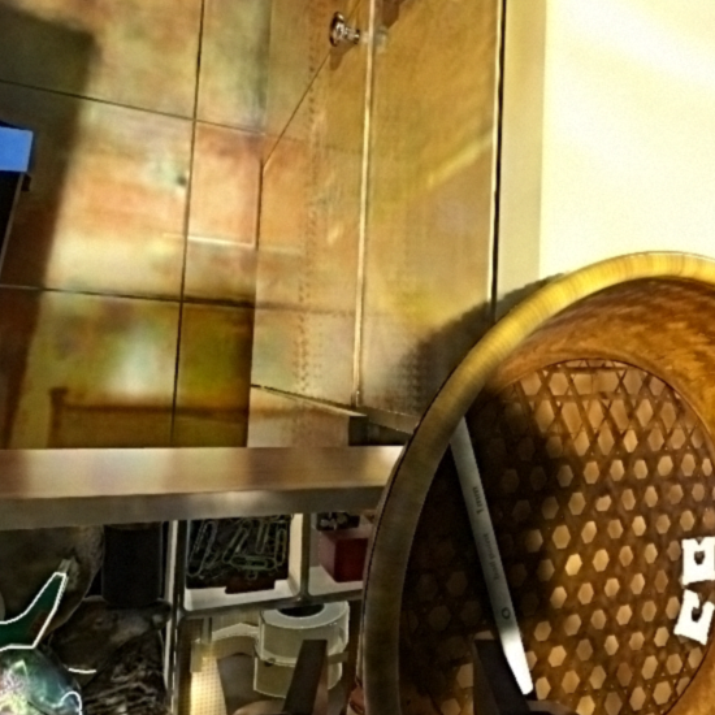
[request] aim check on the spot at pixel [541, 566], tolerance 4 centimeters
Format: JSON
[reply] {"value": false}
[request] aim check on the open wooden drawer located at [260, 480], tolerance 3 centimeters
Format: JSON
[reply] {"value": false}
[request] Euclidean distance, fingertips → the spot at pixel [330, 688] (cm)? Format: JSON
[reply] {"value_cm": 23.8}
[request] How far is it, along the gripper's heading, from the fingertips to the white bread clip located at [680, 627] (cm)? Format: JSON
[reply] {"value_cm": 10.8}
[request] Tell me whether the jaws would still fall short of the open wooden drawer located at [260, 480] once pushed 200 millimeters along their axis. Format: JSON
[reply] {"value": false}
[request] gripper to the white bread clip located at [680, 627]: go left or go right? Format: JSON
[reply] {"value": "right"}
